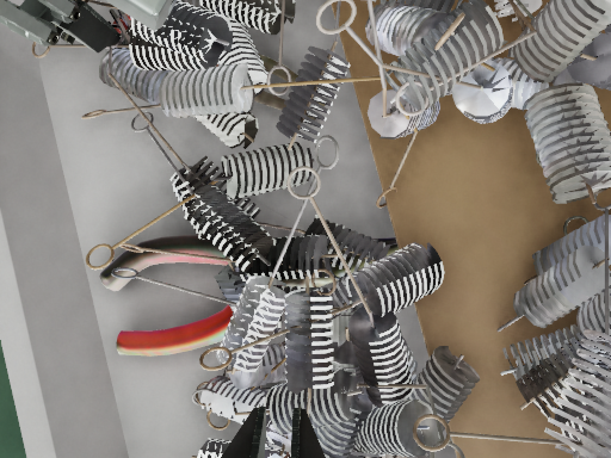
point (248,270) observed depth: 0.26 meters
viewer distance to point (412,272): 0.25 meters
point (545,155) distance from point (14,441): 0.99 meters
